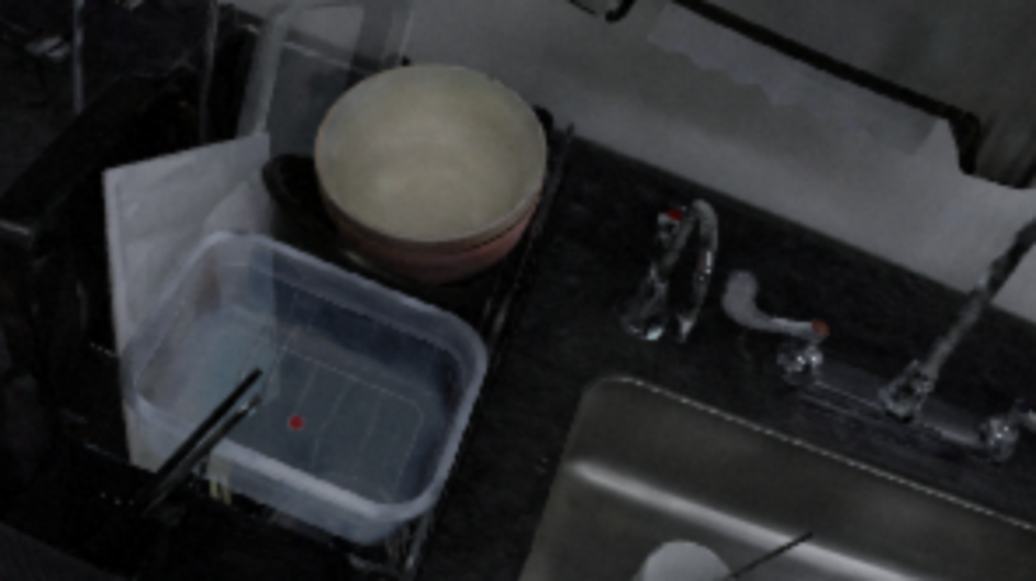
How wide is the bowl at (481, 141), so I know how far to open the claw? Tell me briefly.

Around 152 mm, I'd say.

